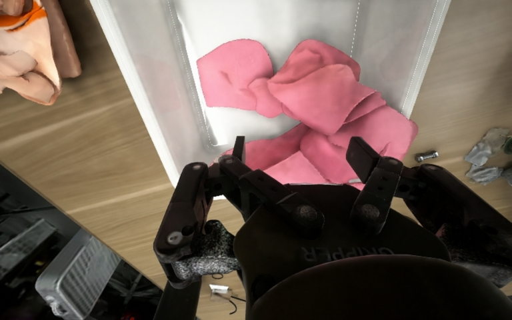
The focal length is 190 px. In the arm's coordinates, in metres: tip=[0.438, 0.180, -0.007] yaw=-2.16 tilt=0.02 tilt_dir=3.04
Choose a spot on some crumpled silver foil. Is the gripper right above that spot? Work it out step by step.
Crumpled silver foil: at (481, 150)
Spot straight below the gripper: (281, 108)
Offset right in the picture ≈ 0.346 m
Offset up in the picture ≈ -0.091 m
Picture right, in the arm's axes = (cos(yaw), sin(yaw)) = (cos(-2.16), sin(-2.16)) = (-0.556, -0.831)
Picture up, in the arm's axes = (-sin(yaw), cos(yaw)) = (0.831, -0.556)
Move = offset right × picture right + offset up × picture up = 0.346 × (-0.556, -0.831) + (-0.091) × (0.831, -0.556) = (-0.268, -0.237) m
Target = tip + move = (0.438, 0.180) + (-0.268, -0.237) = (0.170, -0.057) m
Length of the move = √((-0.268)² + (-0.237)²) = 0.358 m
Lined up (within 0.02 m)? 0.358 ≥ 0.02, so no
